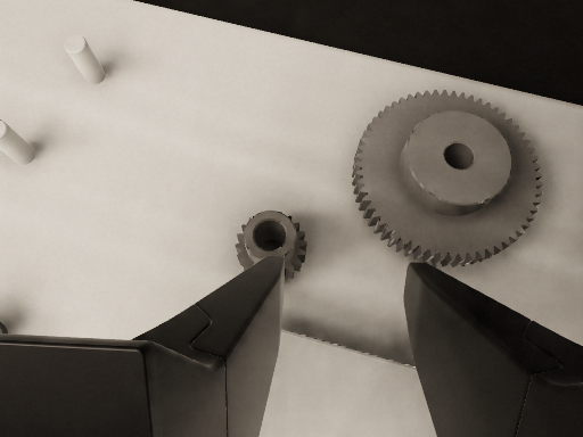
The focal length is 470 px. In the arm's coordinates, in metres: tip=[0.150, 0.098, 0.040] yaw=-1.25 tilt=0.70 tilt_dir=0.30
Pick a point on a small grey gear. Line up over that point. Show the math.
Small grey gear: at (257, 232)
Spot straight below the gripper: (328, 308)
Offset right in the image ≈ -0.024 m
Offset up in the image ≈ 0.021 m
Image right, in the arm's axes = (cos(yaw), sin(yaw)) = (cos(-1.25), sin(-1.25)) = (0.315, -0.949)
Image up, in the arm's axes = (-sin(yaw), cos(yaw)) = (0.949, 0.315)
Move = offset right × image right + offset up × image up = -0.024 × (0.315, -0.949) + 0.021 × (0.949, 0.315) = (0.012, 0.029) m
Target = tip + move = (0.150, 0.098) + (0.012, 0.029) = (0.162, 0.127) m
Length of the move = √(0.012² + 0.029²) = 0.031 m
Lined up to begin with (within 0.02 m)? 0.031 ≥ 0.02, so no
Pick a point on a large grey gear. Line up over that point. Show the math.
Large grey gear: at (416, 151)
Spot straight below the gripper: (328, 308)
Offset right in the image ≈ 0.024 m
Offset up in the image ≈ 0.048 m
Image right, in the arm's axes = (cos(yaw), sin(yaw)) = (cos(-1.25), sin(-1.25)) = (0.315, -0.949)
Image up, in the arm's axes = (-sin(yaw), cos(yaw)) = (0.949, 0.315)
Move = offset right × image right + offset up × image up = 0.024 × (0.315, -0.949) + 0.048 × (0.949, 0.315) = (0.053, -0.008) m
Target = tip + move = (0.150, 0.098) + (0.053, -0.008) = (0.203, 0.090) m
Length of the move = √(0.053² + (-0.008)²) = 0.054 m
Lined up to begin with (within 0.02 m)? 0.054 ≥ 0.02, so no
